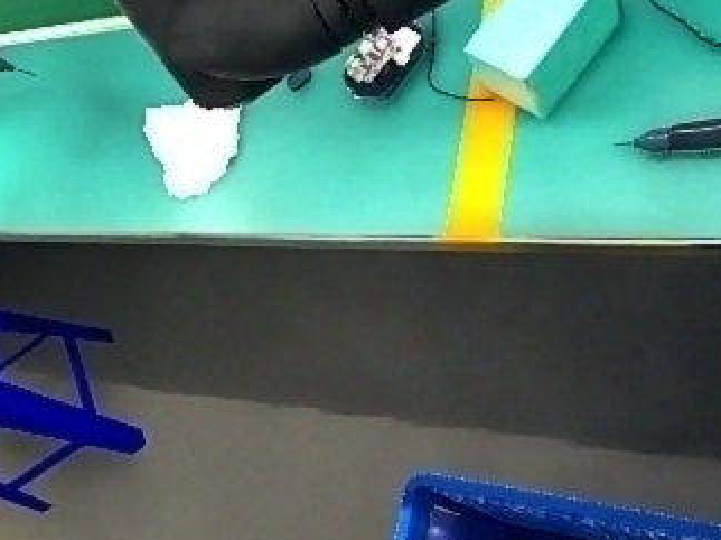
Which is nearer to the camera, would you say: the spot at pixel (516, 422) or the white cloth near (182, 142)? the white cloth near (182, 142)
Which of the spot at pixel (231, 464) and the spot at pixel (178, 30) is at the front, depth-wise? the spot at pixel (178, 30)
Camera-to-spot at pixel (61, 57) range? 1.48 m
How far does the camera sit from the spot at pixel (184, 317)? 2.08 m
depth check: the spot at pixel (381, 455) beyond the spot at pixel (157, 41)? yep
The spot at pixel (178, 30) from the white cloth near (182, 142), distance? 0.84 m
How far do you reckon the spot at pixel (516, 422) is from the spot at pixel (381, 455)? 0.28 m
